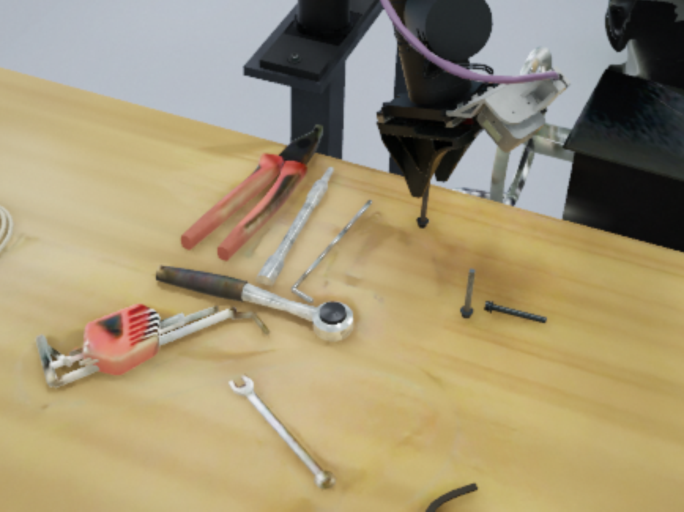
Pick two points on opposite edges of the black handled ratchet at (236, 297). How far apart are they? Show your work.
Actual size: about 19.0 cm
Opposite edges: (156, 277), (352, 326)
Apparent size = sqrt((352 - 156)^2 + (326 - 277)^2) = 202 px
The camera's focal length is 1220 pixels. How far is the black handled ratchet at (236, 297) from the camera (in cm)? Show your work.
Distance from the camera = focal length * actual size / apparent size = 1220 * 19.0 / 202 = 114.8 cm
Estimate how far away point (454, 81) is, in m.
1.057
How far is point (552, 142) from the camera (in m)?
1.269
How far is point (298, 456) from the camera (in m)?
0.967
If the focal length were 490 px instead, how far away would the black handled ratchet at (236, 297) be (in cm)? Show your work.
Distance from the camera = focal length * actual size / apparent size = 490 * 19.0 / 202 = 46.1 cm
